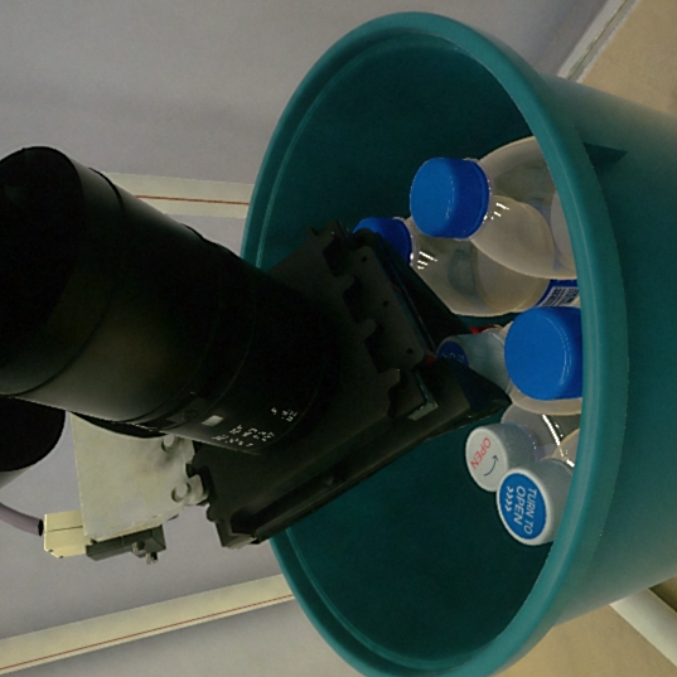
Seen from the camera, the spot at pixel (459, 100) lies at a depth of 30.9 centimetres.
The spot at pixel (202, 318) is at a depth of 17.0 centimetres.
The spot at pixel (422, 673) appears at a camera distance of 23.4 centimetres.
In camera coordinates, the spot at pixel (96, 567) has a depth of 65.1 centimetres.
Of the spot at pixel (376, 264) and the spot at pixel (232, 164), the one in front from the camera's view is the spot at pixel (376, 264).
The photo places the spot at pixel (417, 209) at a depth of 27.0 centimetres.
